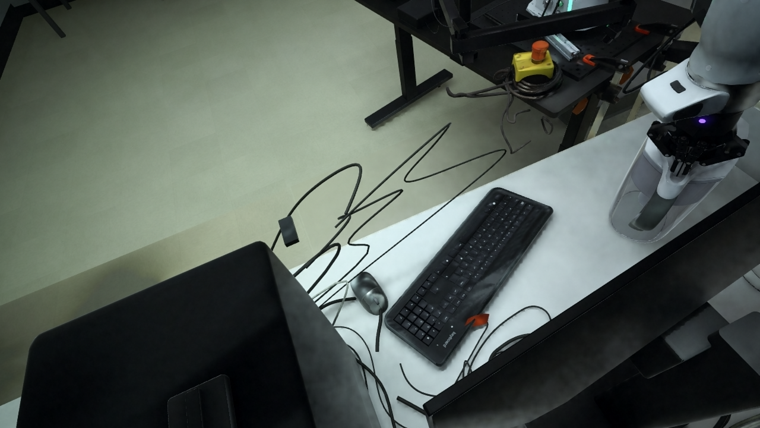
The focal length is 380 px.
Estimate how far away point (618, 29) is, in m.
0.585
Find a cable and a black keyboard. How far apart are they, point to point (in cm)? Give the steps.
Cable: pixel (405, 161), depth ≈ 48.9 cm
Black keyboard: pixel (466, 271), depth ≈ 83.9 cm
Gap in the image plane ≈ 25.3 cm
Depth gap = 83.9 − 48.9 = 35.0 cm
Straight-line distance = √(gap in the image plane² + depth gap²) = √(25.3² + 35.0²) = 43.2 cm
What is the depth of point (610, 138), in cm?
102.1
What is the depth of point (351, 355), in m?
0.728
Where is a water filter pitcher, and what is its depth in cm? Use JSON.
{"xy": [635, 204], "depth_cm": 75.6}
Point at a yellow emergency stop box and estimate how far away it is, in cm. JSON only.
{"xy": [537, 67], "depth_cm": 97.9}
